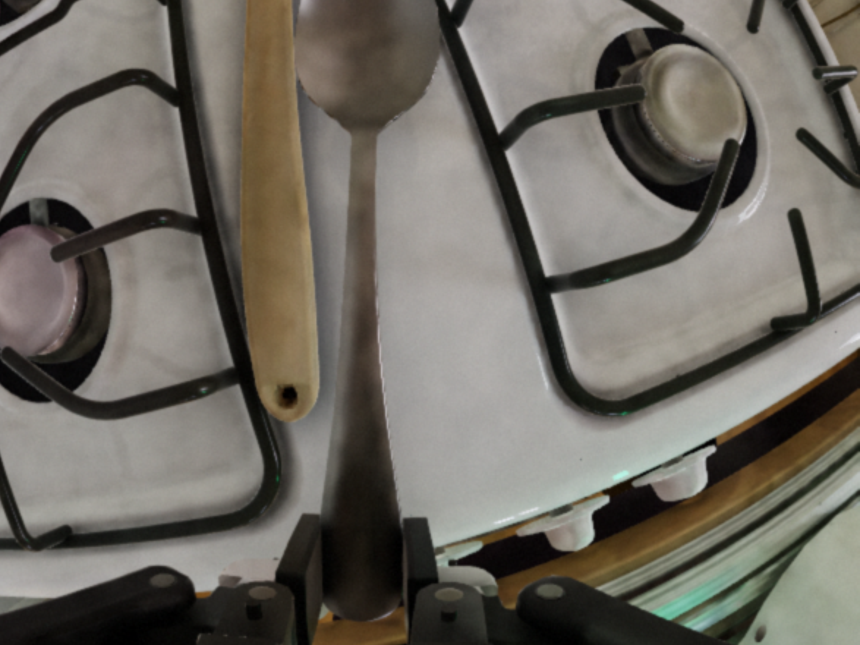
To face the stove grate at (786, 324) head-on, the hand should translate 0.181 m to the right and 0.058 m up.
The approach depth from the fingertips to the stove grate at (786, 324) is about 0.038 m.
